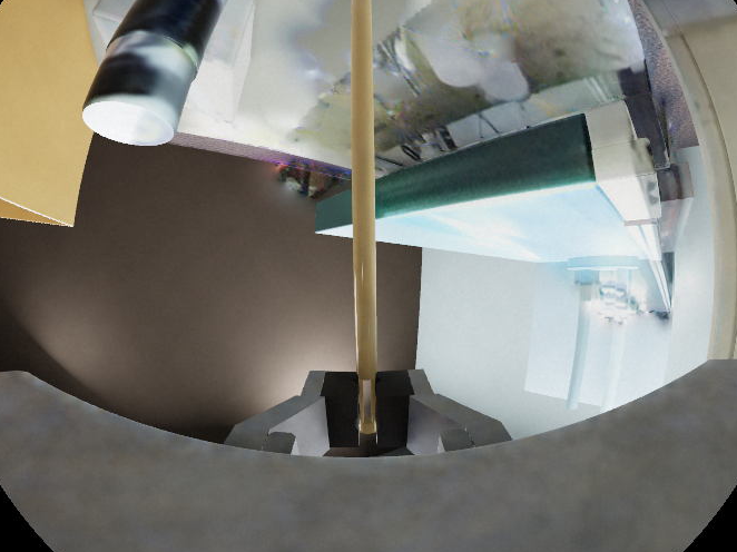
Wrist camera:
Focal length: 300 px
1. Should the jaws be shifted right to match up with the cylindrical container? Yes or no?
no
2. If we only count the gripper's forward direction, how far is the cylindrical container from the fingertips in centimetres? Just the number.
4.5
